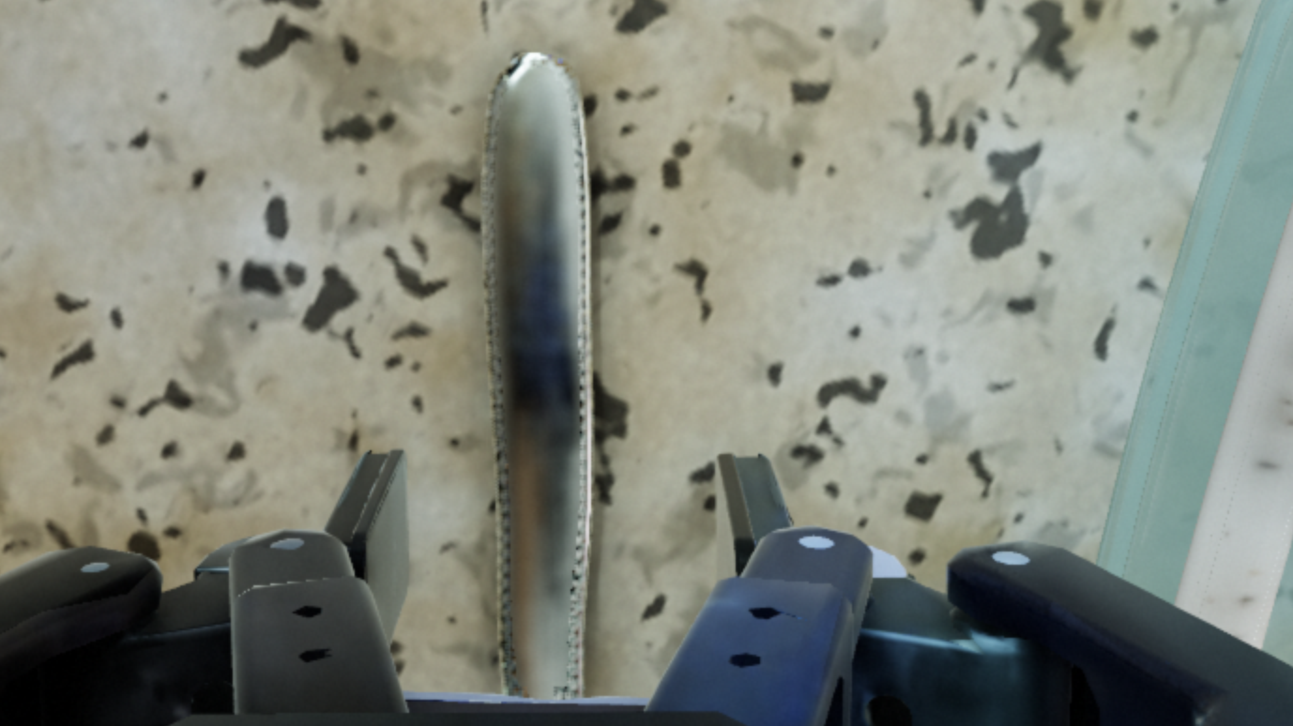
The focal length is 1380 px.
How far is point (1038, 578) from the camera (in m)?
0.129
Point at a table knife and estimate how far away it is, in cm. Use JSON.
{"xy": [547, 361], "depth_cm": 21.2}
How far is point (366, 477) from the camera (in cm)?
17.3
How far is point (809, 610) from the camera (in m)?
0.113
